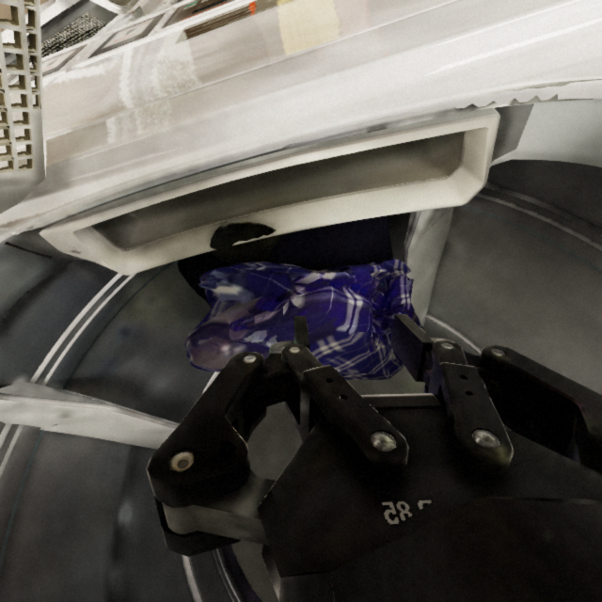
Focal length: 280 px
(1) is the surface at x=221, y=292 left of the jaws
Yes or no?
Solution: yes
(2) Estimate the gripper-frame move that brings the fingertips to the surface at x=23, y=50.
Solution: It's 0.167 metres left, 0.144 metres up and 0.028 metres forward.
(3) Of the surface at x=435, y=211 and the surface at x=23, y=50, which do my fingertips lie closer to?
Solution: Looks like the surface at x=23, y=50.
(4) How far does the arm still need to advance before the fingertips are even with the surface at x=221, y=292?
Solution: Estimated 0.091 metres.
